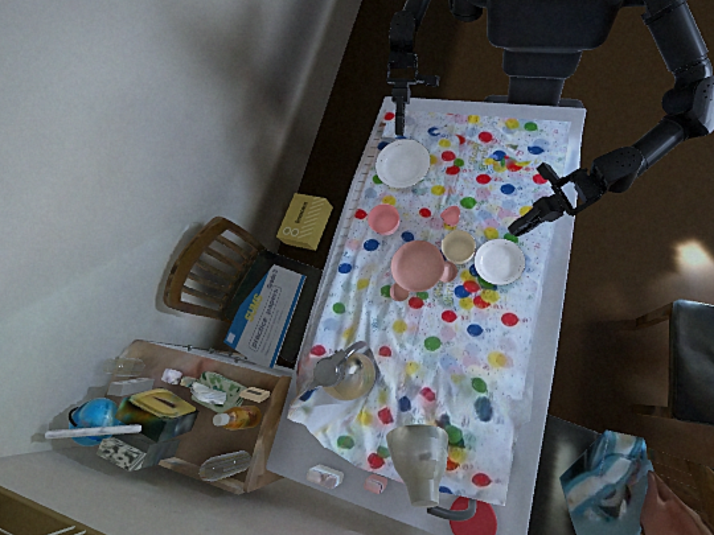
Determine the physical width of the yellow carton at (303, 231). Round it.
0.2 m.
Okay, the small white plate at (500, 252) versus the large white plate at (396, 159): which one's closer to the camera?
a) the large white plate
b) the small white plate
b
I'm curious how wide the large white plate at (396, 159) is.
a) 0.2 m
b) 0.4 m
a
